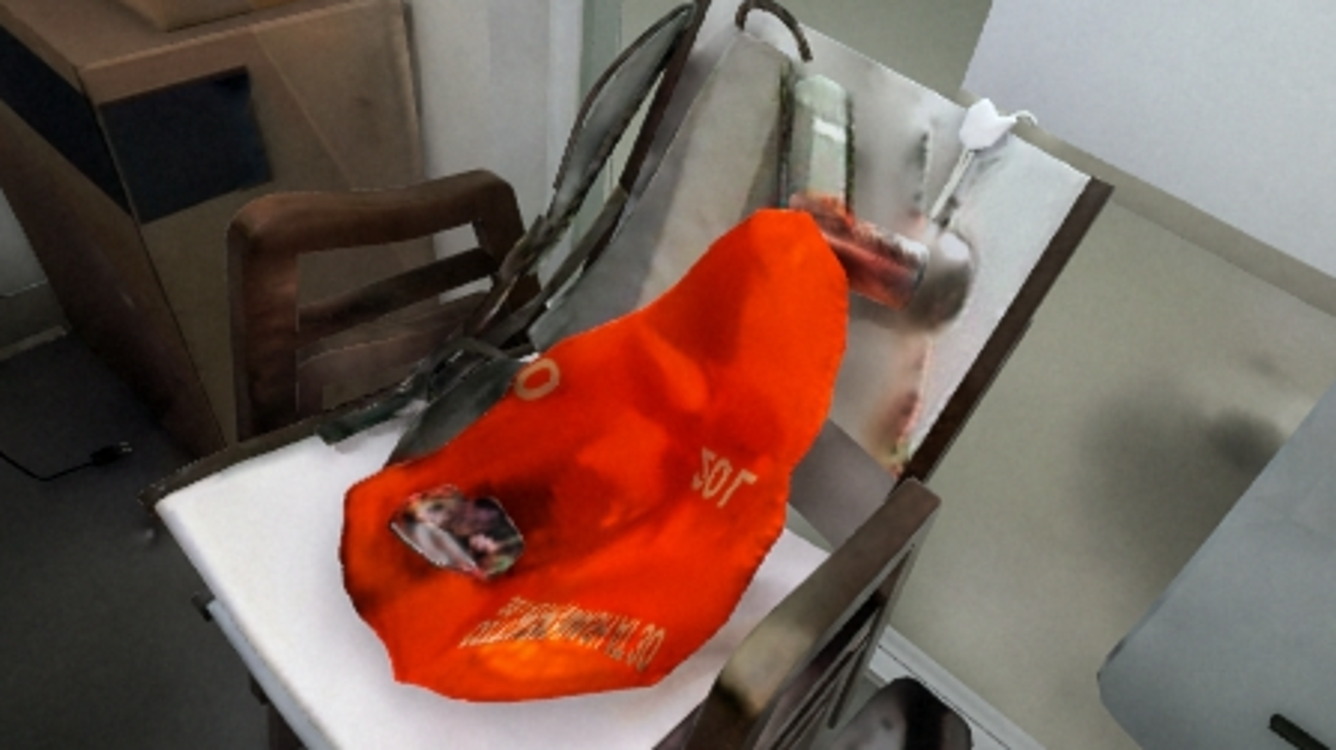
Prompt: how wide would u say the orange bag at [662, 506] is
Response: about 279 mm

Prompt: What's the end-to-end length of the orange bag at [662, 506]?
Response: about 408 mm

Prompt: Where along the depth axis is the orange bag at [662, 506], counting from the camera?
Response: about 717 mm

